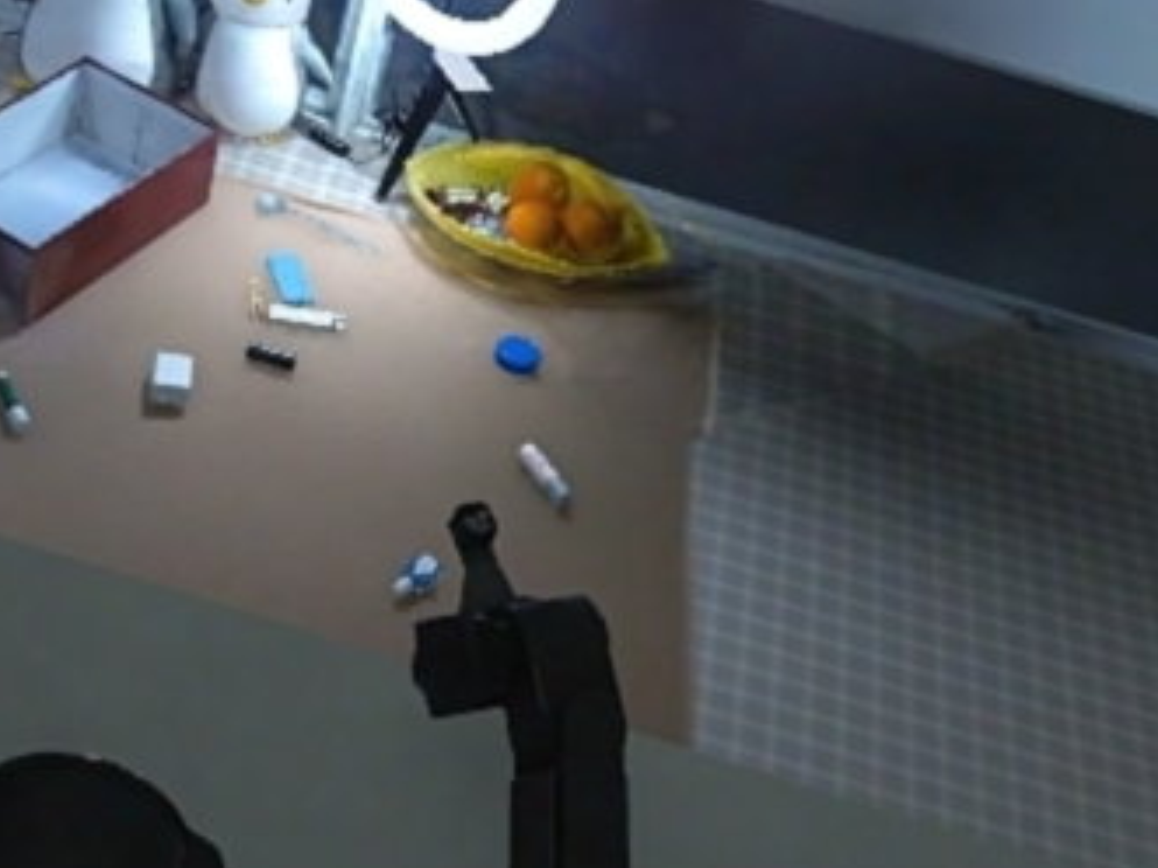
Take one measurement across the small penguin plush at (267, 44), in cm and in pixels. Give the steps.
Real size ≈ 13.2 cm
Opposite edges: (199, 61), (309, 35)
Apparent size = √((309 - 199)² + (61 - 35)²) = 113 px
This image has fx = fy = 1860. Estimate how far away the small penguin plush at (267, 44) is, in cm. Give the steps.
Distance from the camera = focal length × real size / apparent size = 1860 × 13.2 / 113 = 217.3 cm
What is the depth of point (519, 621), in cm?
119.0
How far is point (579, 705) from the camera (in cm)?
116.7
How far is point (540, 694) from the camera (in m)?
1.173
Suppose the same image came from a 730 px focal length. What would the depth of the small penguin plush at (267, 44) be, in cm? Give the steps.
Distance from the camera = focal length × real size / apparent size = 730 × 13.2 / 113 = 85.3 cm
